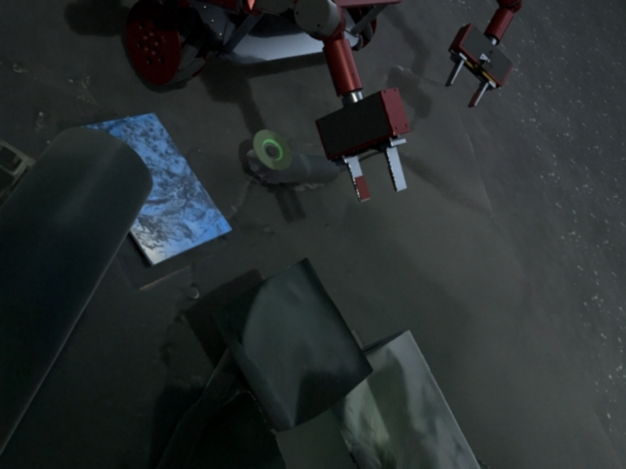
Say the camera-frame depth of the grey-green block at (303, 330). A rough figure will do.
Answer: 100 centimetres
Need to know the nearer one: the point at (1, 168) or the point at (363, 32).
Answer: the point at (1, 168)
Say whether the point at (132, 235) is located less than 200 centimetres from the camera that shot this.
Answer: yes
